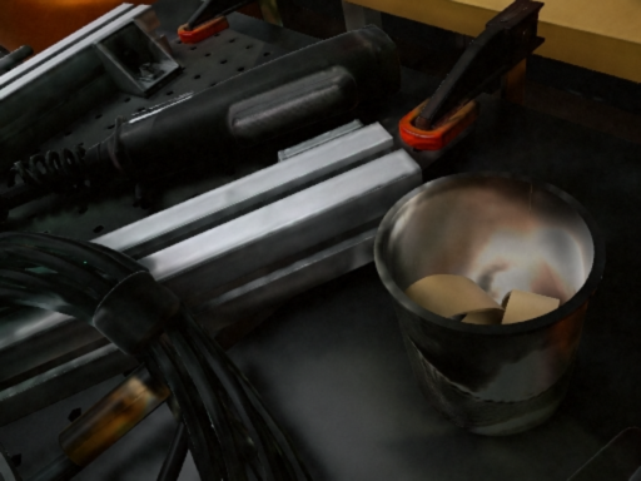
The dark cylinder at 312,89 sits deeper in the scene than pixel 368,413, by 3.3 in.
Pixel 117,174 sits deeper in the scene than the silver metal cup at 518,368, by 5.9 in.
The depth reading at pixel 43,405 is 7.7 in.
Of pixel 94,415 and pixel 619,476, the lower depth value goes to pixel 619,476.
